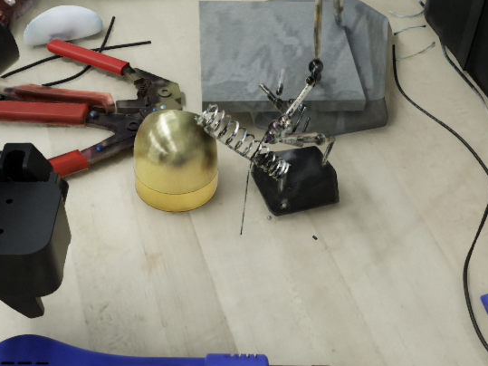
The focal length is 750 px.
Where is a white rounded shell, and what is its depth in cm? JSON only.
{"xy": [45, 26], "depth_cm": 70.8}
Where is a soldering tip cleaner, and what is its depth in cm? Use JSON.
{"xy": [163, 175], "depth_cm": 55.1}
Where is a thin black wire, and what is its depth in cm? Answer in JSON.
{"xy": [467, 145], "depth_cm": 65.1}
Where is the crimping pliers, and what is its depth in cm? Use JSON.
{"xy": [162, 88], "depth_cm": 66.9}
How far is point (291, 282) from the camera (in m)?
0.537
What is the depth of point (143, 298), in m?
0.519
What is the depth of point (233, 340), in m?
0.500
